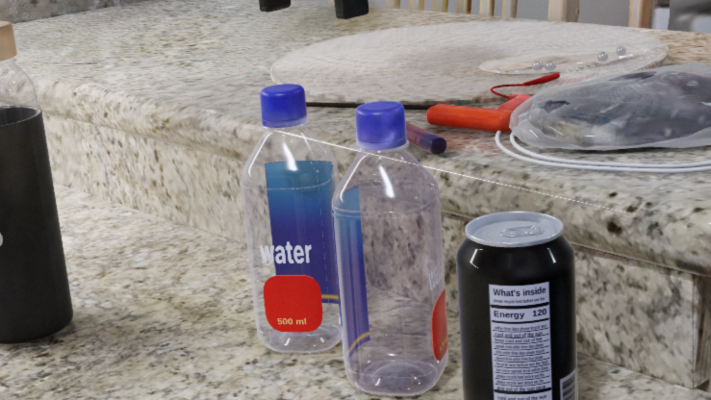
1. is the black can at column 513, row 307 behind the surface at column 18, row 270 depth-wise
1. No
2. Yes
1.
2. is the surface at column 470, row 346 behind the surface at column 289, row 67 depth-wise
1. No
2. Yes
1.
3. is the surface at column 172, row 281 behind the surface at column 29, row 394 depth-wise
1. No
2. Yes
2.
4. is the surface at column 704, row 178 behind the surface at column 458, row 132 depth-wise
1. Yes
2. No
2.
5. Say how far the transparent bottle at column 389, row 352 is from the black can at column 513, row 307.
1. 11.4 centimetres
2. 6.2 centimetres
3. 3.3 centimetres
4. 21.3 centimetres
1.
